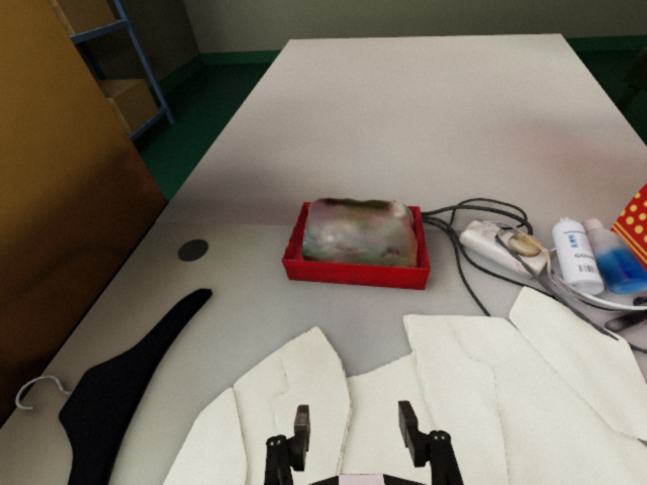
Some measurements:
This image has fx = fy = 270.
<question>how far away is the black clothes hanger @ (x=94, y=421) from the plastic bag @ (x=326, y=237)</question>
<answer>approx. 343 millimetres</answer>
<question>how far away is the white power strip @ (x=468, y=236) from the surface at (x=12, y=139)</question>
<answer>approx. 644 millimetres</answer>
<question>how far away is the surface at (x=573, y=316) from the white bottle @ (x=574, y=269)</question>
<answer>approx. 66 millimetres</answer>
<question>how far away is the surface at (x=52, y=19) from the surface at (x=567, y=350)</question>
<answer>approx. 807 millimetres</answer>
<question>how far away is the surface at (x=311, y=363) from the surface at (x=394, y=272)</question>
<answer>approx. 166 millimetres</answer>
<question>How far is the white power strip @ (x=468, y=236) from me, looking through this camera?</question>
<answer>approx. 446 millimetres</answer>
